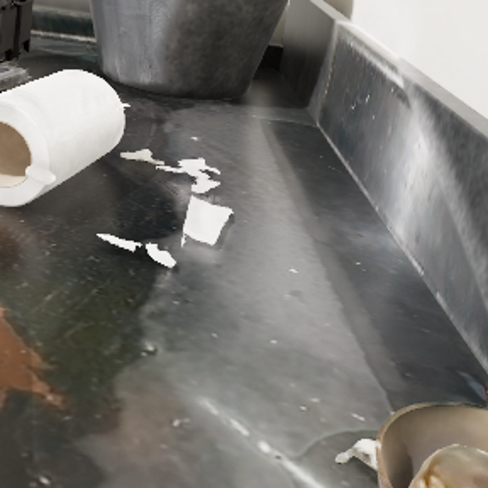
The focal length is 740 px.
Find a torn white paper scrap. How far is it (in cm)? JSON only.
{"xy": [210, 226], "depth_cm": 44.0}
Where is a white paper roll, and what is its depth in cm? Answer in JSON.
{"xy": [80, 121], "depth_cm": 44.2}
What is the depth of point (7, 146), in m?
0.459
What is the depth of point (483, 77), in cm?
42.4
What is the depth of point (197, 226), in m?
0.439
